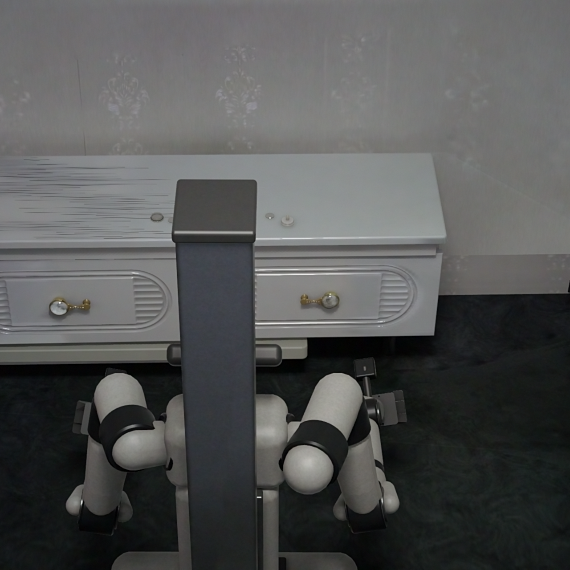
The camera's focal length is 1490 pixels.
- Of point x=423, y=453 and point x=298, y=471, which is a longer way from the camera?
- Point x=423, y=453.
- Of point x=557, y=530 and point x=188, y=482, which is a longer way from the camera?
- Point x=557, y=530.
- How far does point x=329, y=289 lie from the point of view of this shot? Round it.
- 334 centimetres.
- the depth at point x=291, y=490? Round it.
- 324 centimetres.
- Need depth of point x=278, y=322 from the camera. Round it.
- 340 centimetres.
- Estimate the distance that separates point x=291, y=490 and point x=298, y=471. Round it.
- 93 centimetres.
